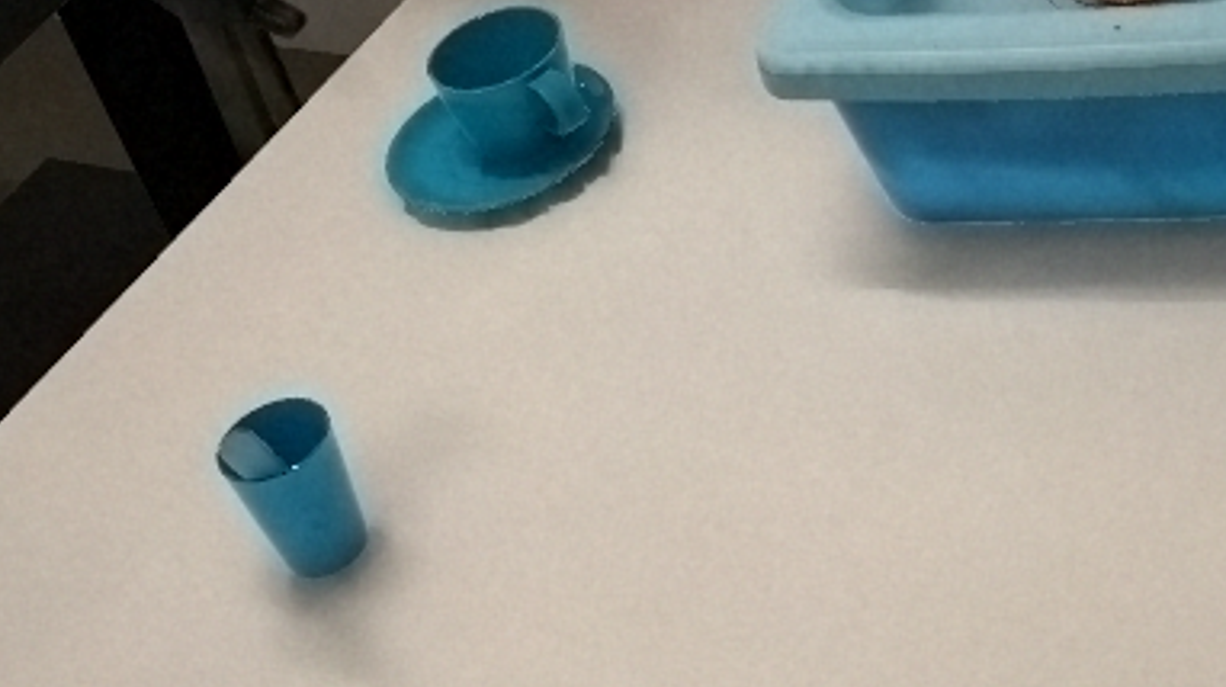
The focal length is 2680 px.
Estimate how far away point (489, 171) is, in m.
1.100
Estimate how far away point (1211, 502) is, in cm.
85.7
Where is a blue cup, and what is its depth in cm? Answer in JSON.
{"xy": [300, 431], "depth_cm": 94.0}
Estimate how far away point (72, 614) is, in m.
0.955
